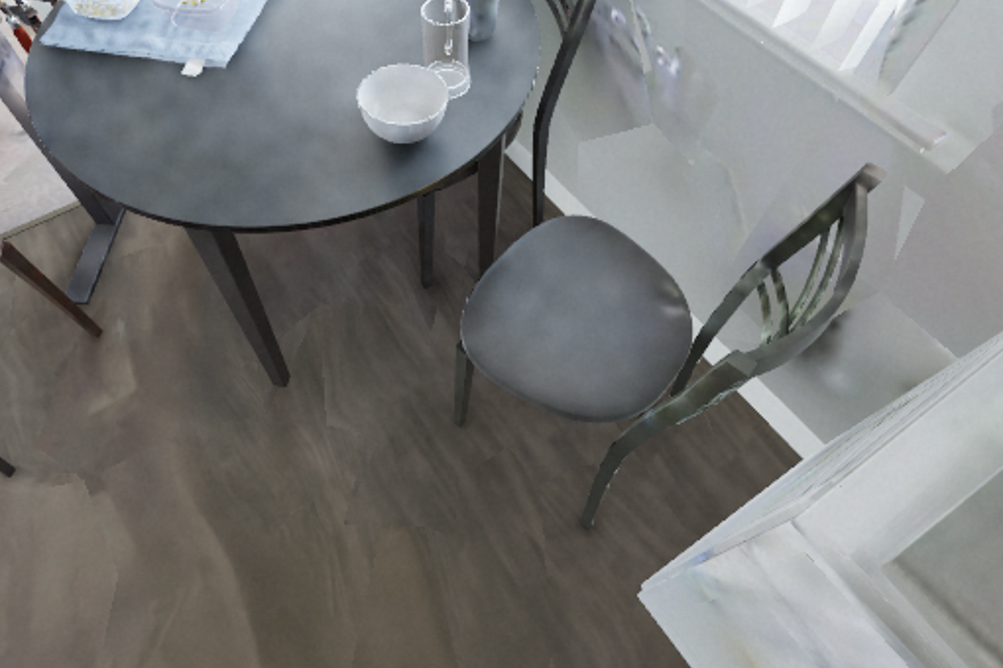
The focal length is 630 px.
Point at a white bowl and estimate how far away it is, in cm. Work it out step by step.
Location: (410, 105)
Edge pixels: (357, 104), (446, 104)
Span in the image = 446 − 357 = 89 px
Real span ≈ 16.1 cm
Distance from the camera = focal length × real span / span in the image = 630 × 16.1 / 89 = 114.0 cm
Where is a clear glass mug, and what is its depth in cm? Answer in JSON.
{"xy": [451, 52], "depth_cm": 114.1}
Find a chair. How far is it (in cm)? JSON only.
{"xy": [575, 348], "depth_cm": 125.8}
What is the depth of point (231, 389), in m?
1.736
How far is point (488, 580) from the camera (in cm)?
148.3
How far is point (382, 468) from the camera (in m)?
1.620
